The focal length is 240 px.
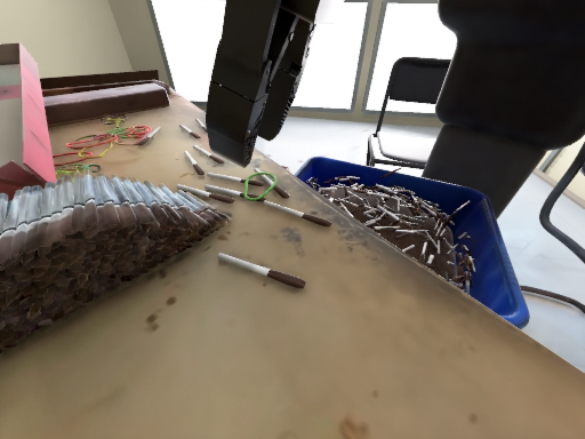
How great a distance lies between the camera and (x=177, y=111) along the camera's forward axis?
441 millimetres

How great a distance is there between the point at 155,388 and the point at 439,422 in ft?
0.422

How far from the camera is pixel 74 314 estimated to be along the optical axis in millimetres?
140

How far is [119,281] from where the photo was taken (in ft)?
0.502

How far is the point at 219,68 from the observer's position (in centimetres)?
12.8

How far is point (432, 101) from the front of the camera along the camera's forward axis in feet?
4.013

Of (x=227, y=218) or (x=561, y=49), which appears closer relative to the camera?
(x=227, y=218)

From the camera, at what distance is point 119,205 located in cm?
15.4

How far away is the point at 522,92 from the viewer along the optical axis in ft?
1.258

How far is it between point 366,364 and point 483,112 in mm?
514

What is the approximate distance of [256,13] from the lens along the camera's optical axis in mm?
109

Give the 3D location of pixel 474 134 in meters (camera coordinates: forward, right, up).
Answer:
(0.465, 0.355, 0.166)

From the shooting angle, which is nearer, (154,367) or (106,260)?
(154,367)

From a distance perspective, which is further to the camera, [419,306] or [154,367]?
[419,306]

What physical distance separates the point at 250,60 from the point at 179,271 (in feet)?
0.451

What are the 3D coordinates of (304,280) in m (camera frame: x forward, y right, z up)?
(0.161, 0.008, -0.041)

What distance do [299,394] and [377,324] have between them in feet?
0.186

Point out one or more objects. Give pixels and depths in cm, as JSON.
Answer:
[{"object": "long block", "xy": [131, 95], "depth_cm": 41.7}, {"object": "black chair", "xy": [576, 166], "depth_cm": 78.8}]
